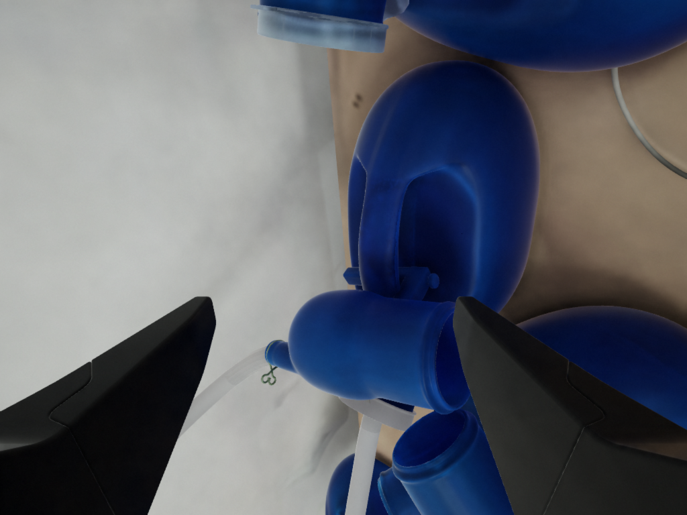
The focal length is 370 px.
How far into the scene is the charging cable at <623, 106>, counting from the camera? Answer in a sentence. From the lens, the charging cable at <623, 106> is about 23.9 cm away.
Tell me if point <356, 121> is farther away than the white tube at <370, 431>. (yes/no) yes
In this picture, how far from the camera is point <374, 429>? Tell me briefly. Point <374, 429> lies at roughly 29.1 cm from the camera.
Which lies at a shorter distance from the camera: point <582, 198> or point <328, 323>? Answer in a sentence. Of point <582, 198> and point <328, 323>, the shallower in depth is point <328, 323>.
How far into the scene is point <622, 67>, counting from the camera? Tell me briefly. Point <622, 67> sits 23.3 cm from the camera.
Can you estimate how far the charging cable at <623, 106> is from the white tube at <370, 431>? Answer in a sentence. The real-world distance between the white tube at <370, 431> and the charging cable at <623, 106> is approximately 28.4 cm.
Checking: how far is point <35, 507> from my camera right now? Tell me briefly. Point <35, 507> appears at a camera distance of 5.3 cm.
